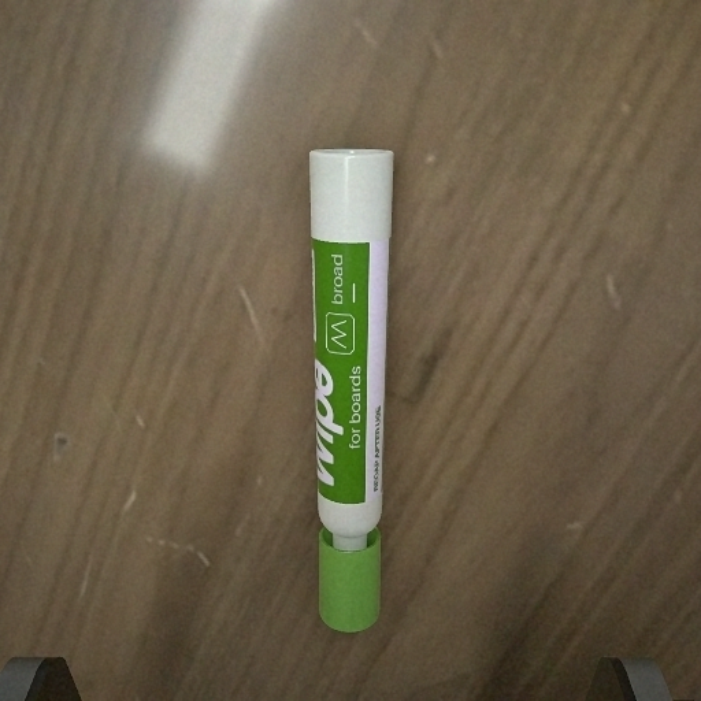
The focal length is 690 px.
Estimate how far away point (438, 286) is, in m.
0.17
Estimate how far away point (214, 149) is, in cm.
15.7
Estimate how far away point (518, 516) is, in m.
0.19
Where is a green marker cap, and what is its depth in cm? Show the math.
Position in the image: (347, 589)
Edges: (319, 579), (380, 579)
Size in pixels = 380 - 319 = 61 px
True size ~ 1.6 cm
Depth = focal length * true size / size in pixels = 690 * 1.6 / 61 = 18.1 cm
